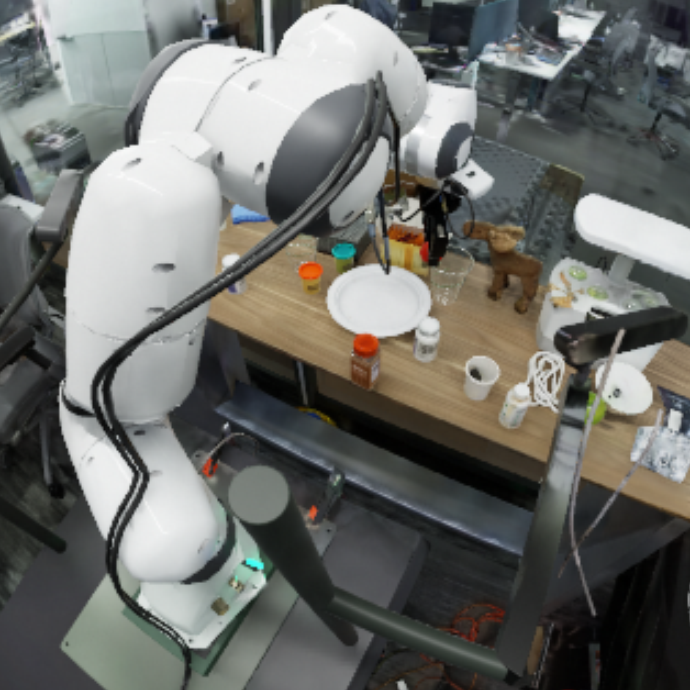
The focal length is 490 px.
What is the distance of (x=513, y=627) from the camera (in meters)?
0.325

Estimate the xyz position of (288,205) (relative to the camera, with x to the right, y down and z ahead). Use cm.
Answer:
(-3.6, -8.6, 29.5)

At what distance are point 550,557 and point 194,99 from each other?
0.450 m

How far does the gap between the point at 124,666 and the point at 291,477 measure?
0.442 m

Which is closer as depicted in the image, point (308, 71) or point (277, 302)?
point (308, 71)

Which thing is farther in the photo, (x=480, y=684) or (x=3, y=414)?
(x=3, y=414)

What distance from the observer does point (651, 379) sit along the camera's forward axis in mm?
890

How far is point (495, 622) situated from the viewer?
150.0cm

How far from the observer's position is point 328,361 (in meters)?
0.944

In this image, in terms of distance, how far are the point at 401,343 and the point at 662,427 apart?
1.820 ft

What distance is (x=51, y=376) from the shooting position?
63.95 inches

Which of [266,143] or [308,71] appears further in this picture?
[308,71]

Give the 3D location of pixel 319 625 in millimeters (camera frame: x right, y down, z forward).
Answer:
(-51, 428, 670)

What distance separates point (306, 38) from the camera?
32.7 cm

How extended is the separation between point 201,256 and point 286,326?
0.709m

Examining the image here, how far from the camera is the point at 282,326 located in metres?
1.008

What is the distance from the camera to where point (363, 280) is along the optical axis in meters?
1.088

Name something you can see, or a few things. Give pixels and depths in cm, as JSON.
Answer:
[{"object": "white plate", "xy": [394, 313], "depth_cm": 102.2}, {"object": "brown plush moose", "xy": [497, 242], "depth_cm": 94.5}, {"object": "white planter machine", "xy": [627, 231], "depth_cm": 72.2}]
